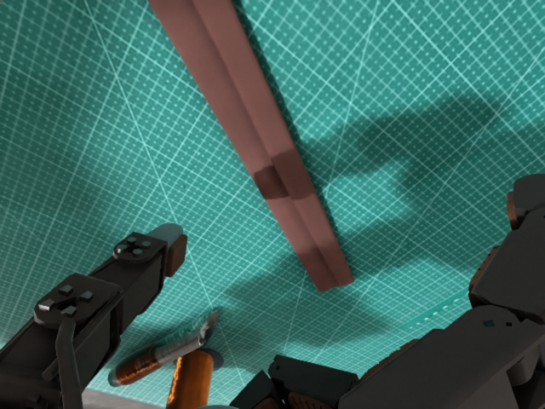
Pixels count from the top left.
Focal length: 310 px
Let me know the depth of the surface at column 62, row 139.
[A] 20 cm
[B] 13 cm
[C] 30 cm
[A]
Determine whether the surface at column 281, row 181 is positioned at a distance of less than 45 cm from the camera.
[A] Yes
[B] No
[A]
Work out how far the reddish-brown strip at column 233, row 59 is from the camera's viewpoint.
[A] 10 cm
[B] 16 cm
[B]
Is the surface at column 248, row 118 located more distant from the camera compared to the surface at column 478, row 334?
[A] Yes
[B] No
[A]
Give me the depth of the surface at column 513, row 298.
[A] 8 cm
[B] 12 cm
[A]
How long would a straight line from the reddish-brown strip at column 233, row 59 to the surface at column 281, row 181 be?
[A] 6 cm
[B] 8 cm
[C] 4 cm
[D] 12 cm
[B]
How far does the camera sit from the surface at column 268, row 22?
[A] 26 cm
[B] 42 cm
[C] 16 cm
[C]
